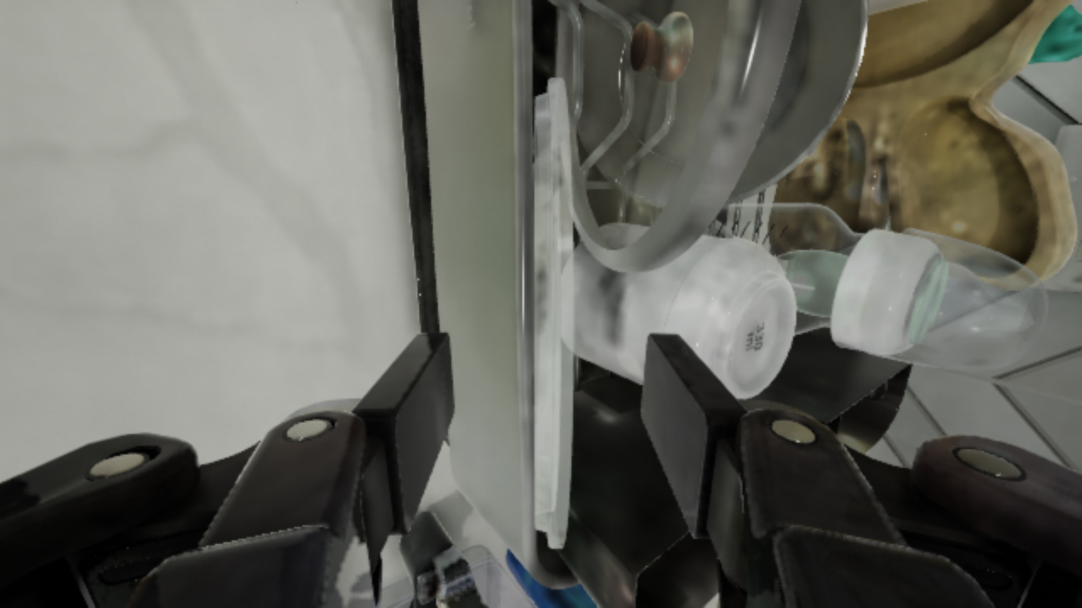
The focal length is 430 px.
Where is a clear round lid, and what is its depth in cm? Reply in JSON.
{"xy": [553, 159], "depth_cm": 9.4}
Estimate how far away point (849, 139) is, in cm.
28.3
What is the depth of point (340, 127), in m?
0.21
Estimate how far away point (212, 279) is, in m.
0.19
